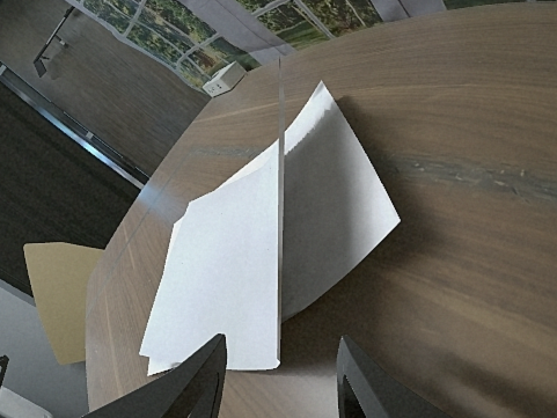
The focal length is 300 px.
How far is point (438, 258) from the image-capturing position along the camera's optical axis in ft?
0.48

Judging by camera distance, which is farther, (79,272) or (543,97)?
(79,272)

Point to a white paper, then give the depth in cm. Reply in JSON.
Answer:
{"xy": [221, 276], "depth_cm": 26.6}

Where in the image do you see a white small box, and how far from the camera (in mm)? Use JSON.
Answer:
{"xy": [224, 80], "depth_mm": 699}

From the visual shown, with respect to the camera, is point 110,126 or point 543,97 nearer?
point 543,97

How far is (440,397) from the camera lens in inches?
4.07

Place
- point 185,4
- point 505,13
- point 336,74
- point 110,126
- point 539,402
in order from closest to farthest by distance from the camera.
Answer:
point 539,402, point 505,13, point 336,74, point 185,4, point 110,126

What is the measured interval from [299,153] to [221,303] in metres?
0.16

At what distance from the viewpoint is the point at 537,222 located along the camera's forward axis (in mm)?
114

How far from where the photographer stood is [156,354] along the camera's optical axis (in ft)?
0.86

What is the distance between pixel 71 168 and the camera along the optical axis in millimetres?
1576

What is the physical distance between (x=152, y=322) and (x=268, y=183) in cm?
20.0

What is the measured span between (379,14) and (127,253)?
620 mm

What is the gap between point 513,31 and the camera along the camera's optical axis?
0.19 metres

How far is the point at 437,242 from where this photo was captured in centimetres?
15.3

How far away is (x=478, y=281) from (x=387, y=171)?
0.358 ft

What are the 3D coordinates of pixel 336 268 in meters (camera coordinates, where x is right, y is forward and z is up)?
(0.033, 0.167, -0.034)

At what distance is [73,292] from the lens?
151.9 centimetres

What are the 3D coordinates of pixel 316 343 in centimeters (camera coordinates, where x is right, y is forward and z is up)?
(2.3, 16.8, -8.1)
